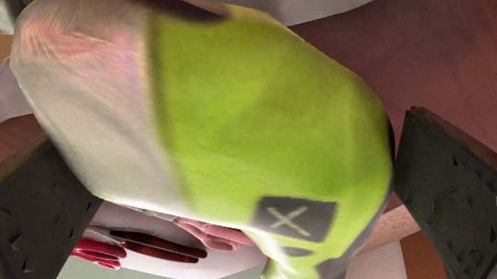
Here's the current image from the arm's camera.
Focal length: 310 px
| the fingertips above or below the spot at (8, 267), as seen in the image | Above. |
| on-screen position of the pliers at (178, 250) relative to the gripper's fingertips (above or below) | Below. |
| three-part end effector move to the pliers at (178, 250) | Left: 2.9 inches, down: 7.6 inches, forward: 6.5 inches. |
